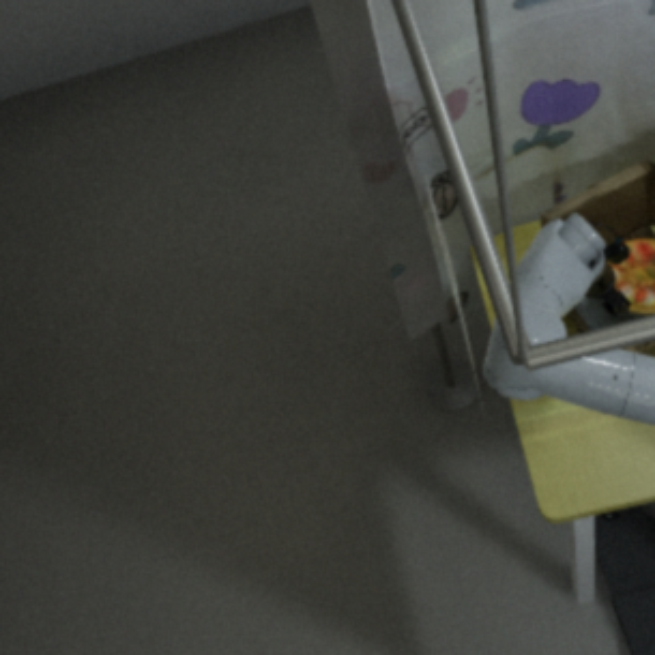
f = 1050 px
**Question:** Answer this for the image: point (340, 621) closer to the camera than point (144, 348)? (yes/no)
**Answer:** Yes

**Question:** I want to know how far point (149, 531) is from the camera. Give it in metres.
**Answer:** 2.86 m

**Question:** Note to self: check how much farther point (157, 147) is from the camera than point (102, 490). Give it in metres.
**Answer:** 0.60 m

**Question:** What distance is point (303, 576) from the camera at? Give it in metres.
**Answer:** 2.72 m

